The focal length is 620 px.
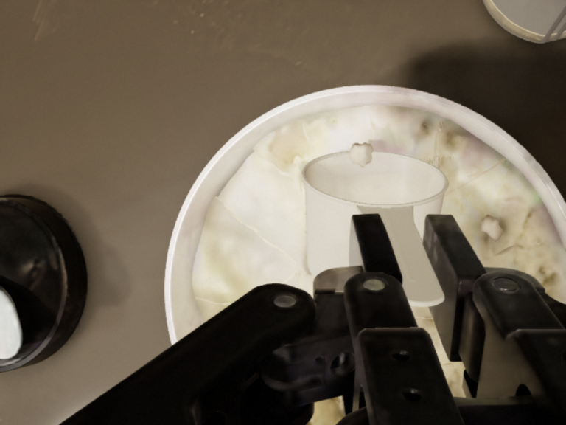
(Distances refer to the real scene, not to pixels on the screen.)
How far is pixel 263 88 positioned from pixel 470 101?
0.104 meters

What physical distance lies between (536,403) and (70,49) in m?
0.327

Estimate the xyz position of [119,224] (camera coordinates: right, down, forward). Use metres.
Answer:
(-0.090, 0.007, 0.343)

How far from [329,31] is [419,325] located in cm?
15.6

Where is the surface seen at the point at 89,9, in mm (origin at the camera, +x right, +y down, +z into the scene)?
(-110, -115, 351)

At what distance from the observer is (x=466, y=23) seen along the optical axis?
300mm

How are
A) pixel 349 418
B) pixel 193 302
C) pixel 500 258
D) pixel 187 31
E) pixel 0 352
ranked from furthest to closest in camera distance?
pixel 187 31 > pixel 0 352 > pixel 193 302 > pixel 500 258 > pixel 349 418

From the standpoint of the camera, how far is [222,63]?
1.084 ft

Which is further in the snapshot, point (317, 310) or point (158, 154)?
point (158, 154)

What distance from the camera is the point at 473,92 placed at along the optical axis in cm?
29.8

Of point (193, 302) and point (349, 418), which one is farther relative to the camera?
point (193, 302)

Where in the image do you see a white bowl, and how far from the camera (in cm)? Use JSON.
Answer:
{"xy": [209, 179], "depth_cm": 26.0}

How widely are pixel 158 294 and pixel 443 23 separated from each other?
0.202 m

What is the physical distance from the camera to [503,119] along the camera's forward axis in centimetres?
29.5

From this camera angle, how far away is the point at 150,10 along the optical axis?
34.2cm

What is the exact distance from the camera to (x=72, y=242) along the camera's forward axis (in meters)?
0.343

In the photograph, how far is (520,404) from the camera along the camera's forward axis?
0.311 ft

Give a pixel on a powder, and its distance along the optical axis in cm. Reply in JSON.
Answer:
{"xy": [279, 198], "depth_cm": 27.2}

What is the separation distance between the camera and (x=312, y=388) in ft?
0.398
